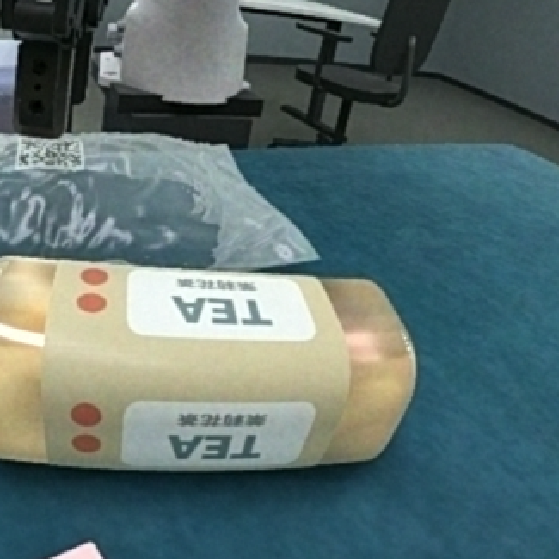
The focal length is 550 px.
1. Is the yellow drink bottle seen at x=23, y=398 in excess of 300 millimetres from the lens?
no
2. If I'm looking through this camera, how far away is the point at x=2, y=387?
146 millimetres
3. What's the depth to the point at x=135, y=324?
163 millimetres
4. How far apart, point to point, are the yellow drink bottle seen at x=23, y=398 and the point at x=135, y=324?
41 millimetres
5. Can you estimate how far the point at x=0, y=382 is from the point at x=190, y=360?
57 millimetres
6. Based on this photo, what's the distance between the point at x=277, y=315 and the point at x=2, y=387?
90 millimetres
